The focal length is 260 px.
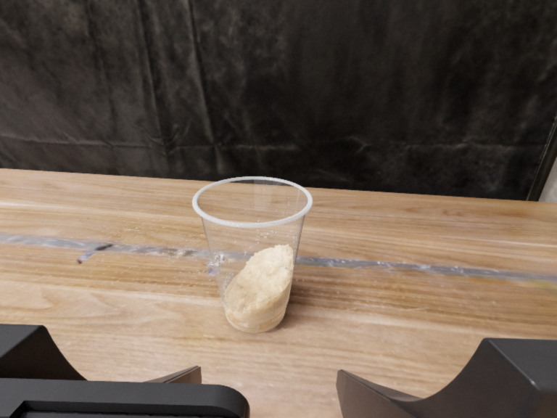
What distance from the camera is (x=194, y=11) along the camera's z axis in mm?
454

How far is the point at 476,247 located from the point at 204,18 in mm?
575

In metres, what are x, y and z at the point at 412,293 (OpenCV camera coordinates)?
(0.148, 0.093, 0.288)

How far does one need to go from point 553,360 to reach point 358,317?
230 mm

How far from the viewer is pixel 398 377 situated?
0.20m

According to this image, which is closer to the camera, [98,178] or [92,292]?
[92,292]

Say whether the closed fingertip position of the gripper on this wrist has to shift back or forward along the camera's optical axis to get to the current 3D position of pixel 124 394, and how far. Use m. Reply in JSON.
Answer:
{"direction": "back", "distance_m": 0.107}

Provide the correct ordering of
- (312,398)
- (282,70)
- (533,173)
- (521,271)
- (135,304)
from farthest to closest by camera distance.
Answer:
(533,173), (282,70), (521,271), (135,304), (312,398)

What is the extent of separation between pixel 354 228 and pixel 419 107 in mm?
294

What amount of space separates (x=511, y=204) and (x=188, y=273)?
608mm

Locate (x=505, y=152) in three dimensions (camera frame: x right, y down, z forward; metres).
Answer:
(0.466, -0.115, 0.534)

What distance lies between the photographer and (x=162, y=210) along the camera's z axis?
0.45 m

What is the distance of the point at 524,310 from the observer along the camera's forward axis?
0.27 meters

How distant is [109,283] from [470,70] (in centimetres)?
66.7

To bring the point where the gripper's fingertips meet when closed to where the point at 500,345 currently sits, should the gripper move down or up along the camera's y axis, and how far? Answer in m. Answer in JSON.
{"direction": "up", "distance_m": 0.066}

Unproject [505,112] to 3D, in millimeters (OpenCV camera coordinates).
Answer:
(439, -187, 503)

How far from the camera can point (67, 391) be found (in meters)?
0.04

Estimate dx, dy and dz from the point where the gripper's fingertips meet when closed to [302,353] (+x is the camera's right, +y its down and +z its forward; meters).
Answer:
(0.026, 0.032, 0.079)

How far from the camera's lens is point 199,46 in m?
0.47

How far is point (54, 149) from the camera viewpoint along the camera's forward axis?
1.940ft

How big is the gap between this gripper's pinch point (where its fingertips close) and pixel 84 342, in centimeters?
18.4

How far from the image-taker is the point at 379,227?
417mm

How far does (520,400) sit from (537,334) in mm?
300

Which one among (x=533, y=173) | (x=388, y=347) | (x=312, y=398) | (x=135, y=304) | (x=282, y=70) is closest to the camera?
(x=312, y=398)

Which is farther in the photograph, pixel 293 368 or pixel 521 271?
pixel 521 271

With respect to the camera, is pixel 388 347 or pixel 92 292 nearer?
pixel 388 347

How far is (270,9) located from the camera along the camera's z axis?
454 mm
